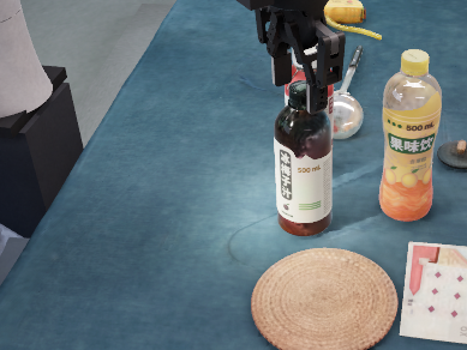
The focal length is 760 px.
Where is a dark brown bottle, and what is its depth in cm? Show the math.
Position in the image: (300, 200)
Endpoints: (275, 168), (331, 167)
Size in the image = sqrt((331 - 275)^2 + (168 - 167)^2) = 56 px
True size ≈ 6.4 cm
Depth = focal length * true size / size in the image = 760 * 6.4 / 56 = 86.9 cm
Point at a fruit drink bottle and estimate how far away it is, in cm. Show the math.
Position in the image: (411, 160)
Endpoints: (384, 143), (434, 146)
Size in the image = sqrt((434 - 384)^2 + (146 - 143)^2) = 50 px
True size ≈ 5.8 cm
Depth = focal length * true size / size in the image = 760 * 5.8 / 50 = 88.2 cm
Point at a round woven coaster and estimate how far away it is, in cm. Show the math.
Position in the image: (294, 308)
Endpoints: (251, 299), (397, 299)
Size in the image = 397 - 251 = 146 px
True size ≈ 15.7 cm
Depth = focal length * true size / size in the image = 760 * 15.7 / 146 = 81.7 cm
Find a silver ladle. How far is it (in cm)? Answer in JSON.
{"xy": [345, 122], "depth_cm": 106.6}
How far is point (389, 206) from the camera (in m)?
0.922
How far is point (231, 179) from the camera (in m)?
0.997
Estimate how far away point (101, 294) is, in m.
0.829
